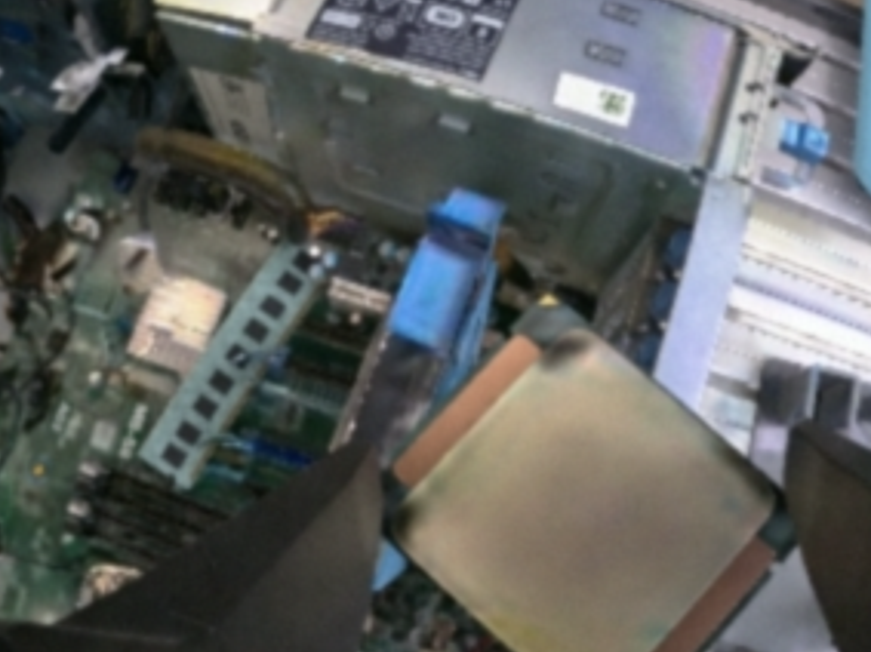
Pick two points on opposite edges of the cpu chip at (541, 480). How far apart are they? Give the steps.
True size ≈ 5.3 cm
Edge pixels: (445, 397), (719, 636)
Apparent size = √((719 - 445)² + (636 - 397)²) = 364 px
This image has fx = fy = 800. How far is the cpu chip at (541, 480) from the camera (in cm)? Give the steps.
Distance = focal length × true size / apparent size = 800 × 5.3 / 364 = 11.6 cm
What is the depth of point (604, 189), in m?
0.289
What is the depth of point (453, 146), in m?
0.292
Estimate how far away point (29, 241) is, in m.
0.344
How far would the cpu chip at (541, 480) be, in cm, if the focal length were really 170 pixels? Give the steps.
Distance = focal length × true size / apparent size = 170 × 5.3 / 364 = 2.5 cm
